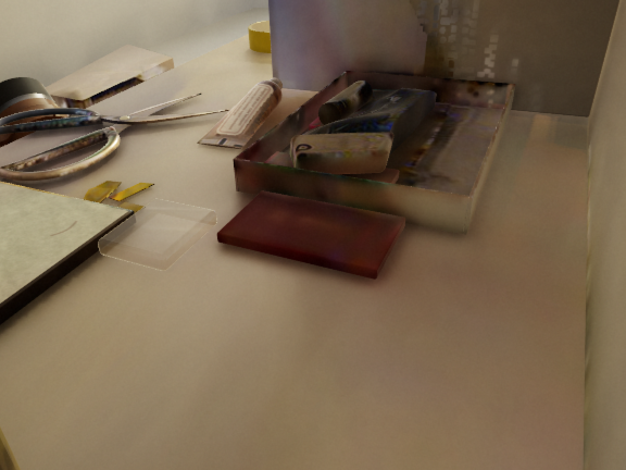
Q: Give me the range from the camera to the clear plastic case at (x=149, y=235). Give it in inches. Number only.
A: 11
Q: Where along the depth axis is the tube at (x=253, y=106), counting from the camera in inches? Number only.
A: 17
Q: Out of the red box at (x=333, y=246) and the spot at pixel (x=91, y=120), which is closer in?
A: red box at (x=333, y=246)
Q: The yellow scrap at (x=104, y=192) vs the metal scissors at (x=120, y=121): is the first one nearer the camera?
A: yes
Q: Determine whether the spot at pixel (x=479, y=132) or the spot at pixel (x=105, y=225) is closer to the camera.
A: spot at pixel (x=105, y=225)
Q: Depth reading at the spot at pixel (x=465, y=161) in inches? Number only.
A: 15
